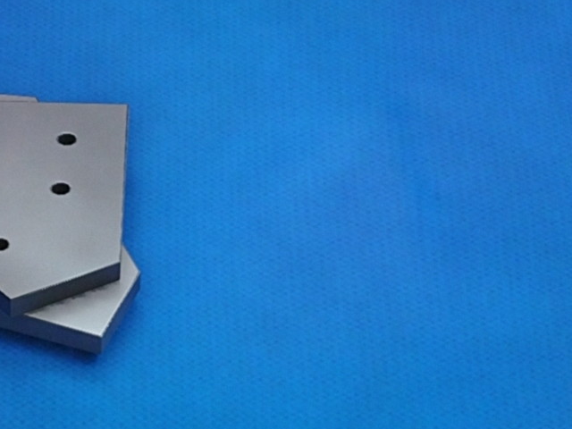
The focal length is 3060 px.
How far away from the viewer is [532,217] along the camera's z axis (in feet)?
2.115

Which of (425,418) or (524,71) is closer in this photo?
(425,418)

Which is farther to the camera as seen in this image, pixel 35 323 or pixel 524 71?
pixel 524 71

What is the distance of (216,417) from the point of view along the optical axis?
59.2 cm

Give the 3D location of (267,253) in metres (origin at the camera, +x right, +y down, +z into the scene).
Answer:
(-0.004, 0.008, 0.631)

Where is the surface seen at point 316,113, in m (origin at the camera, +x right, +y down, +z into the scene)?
(0.007, -0.022, 0.668)

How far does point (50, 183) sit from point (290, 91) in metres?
0.073

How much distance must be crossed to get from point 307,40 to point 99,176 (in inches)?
3.23

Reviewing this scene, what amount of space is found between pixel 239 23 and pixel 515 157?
0.244ft

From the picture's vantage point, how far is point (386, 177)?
0.652m

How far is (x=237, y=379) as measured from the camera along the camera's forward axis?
0.601 meters

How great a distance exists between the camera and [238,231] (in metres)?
0.636

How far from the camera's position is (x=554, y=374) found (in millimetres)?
608

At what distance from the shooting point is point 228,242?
24.91 inches

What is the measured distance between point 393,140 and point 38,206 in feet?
0.286

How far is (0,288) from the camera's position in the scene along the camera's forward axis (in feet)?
1.959

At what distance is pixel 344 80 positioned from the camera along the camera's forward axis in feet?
2.223

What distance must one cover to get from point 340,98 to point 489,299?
7.1 cm

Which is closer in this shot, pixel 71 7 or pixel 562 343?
pixel 562 343

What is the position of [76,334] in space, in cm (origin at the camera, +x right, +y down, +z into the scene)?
(-4.1, 2.3, 59.8)
